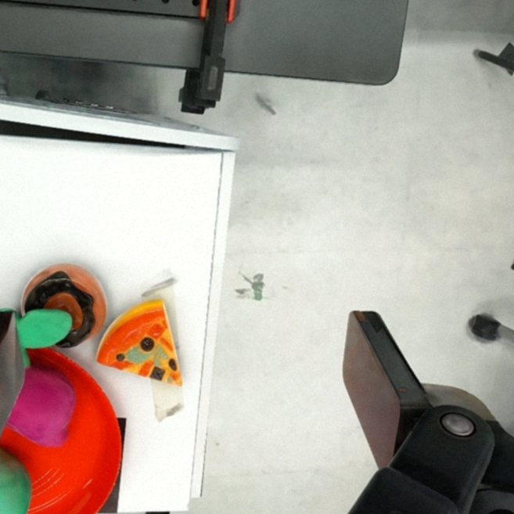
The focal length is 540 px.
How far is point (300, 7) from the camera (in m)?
0.472
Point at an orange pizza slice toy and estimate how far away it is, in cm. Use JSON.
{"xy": [156, 357], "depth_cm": 39.6}
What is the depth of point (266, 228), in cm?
126.6
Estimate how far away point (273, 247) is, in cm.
127.9
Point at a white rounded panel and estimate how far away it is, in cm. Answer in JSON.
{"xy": [138, 129], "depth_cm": 32.9}
